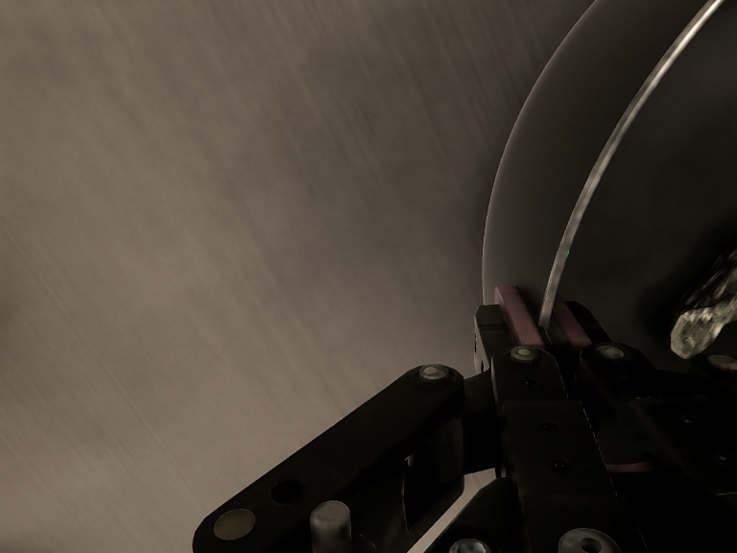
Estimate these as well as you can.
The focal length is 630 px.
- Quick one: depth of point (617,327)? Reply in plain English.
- I'd estimate 25.5cm.
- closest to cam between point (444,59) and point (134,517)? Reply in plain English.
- It's point (444,59).
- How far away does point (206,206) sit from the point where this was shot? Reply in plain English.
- 24.8cm, roughly.
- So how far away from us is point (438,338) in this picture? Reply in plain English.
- Depth: 26.8cm.
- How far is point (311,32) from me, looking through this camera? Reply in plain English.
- The camera is 22.4cm from point (311,32).
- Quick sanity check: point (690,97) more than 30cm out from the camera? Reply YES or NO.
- NO
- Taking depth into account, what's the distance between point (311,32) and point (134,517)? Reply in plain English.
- 23.8cm
